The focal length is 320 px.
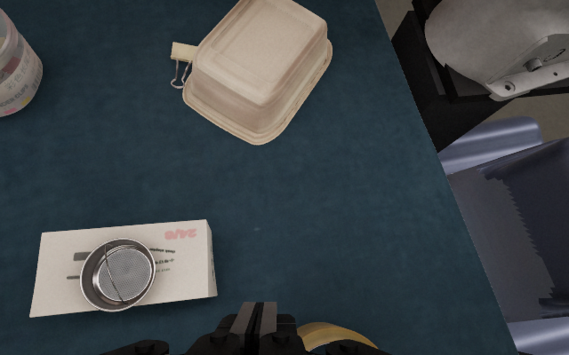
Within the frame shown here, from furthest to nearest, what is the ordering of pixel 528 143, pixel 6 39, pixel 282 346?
pixel 528 143 → pixel 6 39 → pixel 282 346

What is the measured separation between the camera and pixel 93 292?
0.23 meters

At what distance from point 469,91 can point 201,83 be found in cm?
32.4

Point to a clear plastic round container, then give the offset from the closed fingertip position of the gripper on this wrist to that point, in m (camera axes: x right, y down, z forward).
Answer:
(26, 75), offset (-0.252, -0.164, 0.202)

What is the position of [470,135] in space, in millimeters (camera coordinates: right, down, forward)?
(463, -105, 805)

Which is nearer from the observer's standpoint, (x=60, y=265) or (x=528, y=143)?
(x=60, y=265)

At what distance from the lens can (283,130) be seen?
37.1cm

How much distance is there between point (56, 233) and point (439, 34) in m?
0.46

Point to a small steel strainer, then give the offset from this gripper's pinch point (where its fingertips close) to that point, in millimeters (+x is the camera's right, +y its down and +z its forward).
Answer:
[105,267], offset (-125, 7, 118)

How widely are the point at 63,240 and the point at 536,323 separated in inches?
34.43

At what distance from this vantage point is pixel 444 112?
0.47 meters

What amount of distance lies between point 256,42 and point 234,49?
0.084 feet

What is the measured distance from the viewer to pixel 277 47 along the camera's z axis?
0.35 meters

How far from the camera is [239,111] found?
13.60 inches

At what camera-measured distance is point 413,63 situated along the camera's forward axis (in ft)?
1.52

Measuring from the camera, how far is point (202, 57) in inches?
12.98

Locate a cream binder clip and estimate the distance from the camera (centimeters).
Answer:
(186, 56), 38.0 centimeters

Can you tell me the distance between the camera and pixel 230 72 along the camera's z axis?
327 mm

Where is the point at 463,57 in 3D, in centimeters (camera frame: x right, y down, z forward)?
(21.9, -14.8, 39.7)

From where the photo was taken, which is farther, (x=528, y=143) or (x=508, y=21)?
(x=528, y=143)
